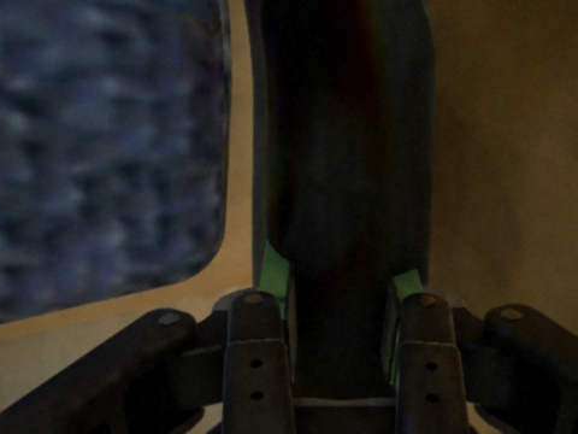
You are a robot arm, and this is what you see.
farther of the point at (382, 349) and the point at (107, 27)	the point at (107, 27)
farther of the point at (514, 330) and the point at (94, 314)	the point at (94, 314)
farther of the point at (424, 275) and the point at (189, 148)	the point at (189, 148)
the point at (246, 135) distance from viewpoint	33.2 centimeters
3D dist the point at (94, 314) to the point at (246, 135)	13.6 centimeters
